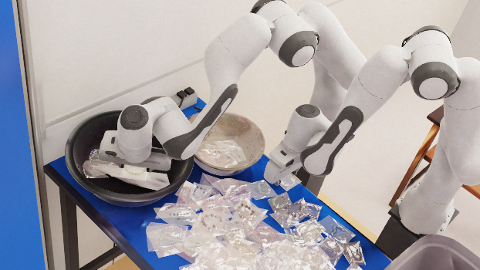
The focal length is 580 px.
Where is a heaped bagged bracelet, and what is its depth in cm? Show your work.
Position in the image: (193, 237)
Edges: (181, 238), (216, 238)
Apparent size = 216 - 181 = 35 px
Actual size ≈ 9.7 cm
Distance from the camera = focal length × actual size / apparent size = 580 × 9.7 / 35 = 160.7 cm
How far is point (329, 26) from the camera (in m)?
1.551
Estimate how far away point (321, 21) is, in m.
1.527
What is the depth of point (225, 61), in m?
1.443
